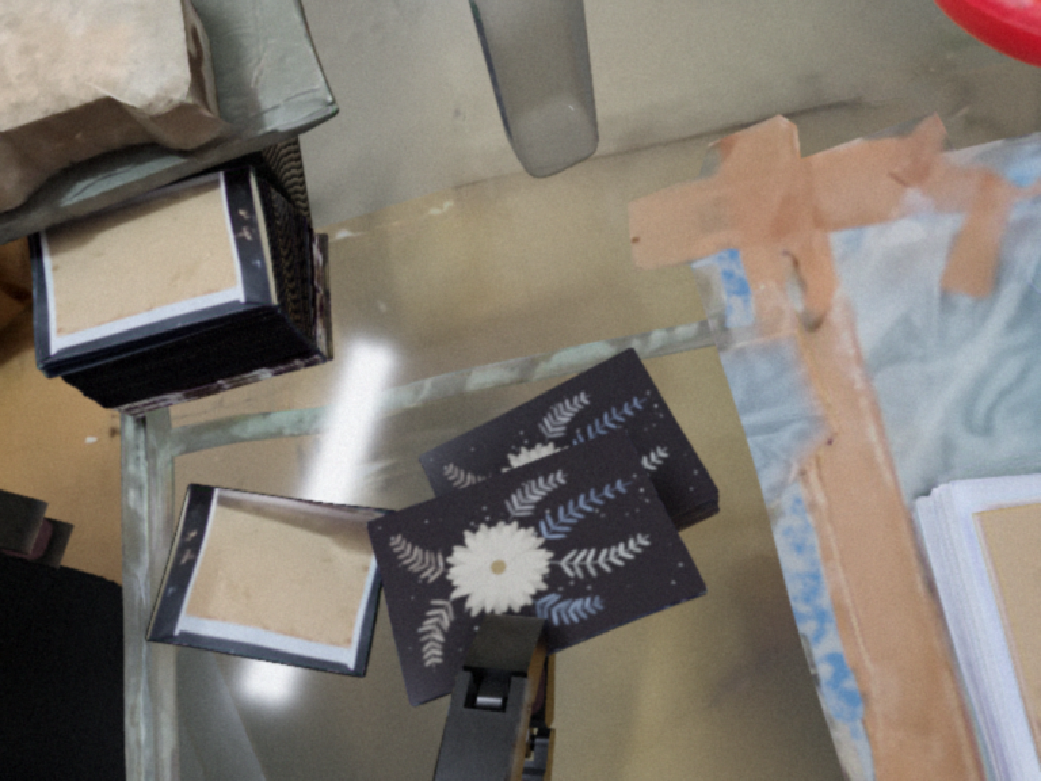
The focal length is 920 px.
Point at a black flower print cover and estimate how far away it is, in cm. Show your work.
Position in the image: (613, 537)
Opposite edges: (389, 615), (666, 511)
Apparent span = √((666 - 389)² + (615 - 511)²) = 296 px
Actual span ≈ 17.2 cm
Depth = focal length · actual span / apparent span = 920 · 17.2 / 296 = 53.5 cm
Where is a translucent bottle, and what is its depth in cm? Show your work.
Position in the image: (536, 110)
Opposite edges: (493, 90), (592, 79)
Apparent span = √((592 - 493)² + (90 - 79)²) = 100 px
Actual span ≈ 7.4 cm
Depth = focal length · actual span / apparent span = 920 · 7.4 / 100 = 68.1 cm
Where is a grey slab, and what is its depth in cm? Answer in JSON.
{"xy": [285, 83], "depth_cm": 64.6}
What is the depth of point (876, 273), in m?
0.701
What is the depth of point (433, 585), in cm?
53.8
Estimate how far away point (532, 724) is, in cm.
51.3
